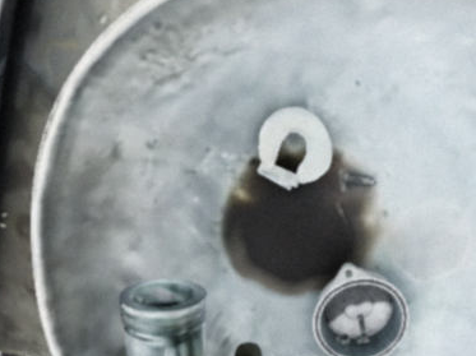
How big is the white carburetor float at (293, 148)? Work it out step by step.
True size ≈ 3.8 cm
Edge pixels: (259, 147), (331, 150)
Apparent size = √((331 − 259)² + (150 − 147)²) = 72 px
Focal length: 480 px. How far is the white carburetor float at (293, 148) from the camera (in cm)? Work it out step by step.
Depth = focal length × true size / apparent size = 480 × 3.8 / 72 = 25.3 cm
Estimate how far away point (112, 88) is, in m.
0.19
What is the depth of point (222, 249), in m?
0.28
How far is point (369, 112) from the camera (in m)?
0.24
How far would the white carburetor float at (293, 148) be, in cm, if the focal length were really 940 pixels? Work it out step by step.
Depth = focal length × true size / apparent size = 940 × 3.8 / 72 = 49.6 cm
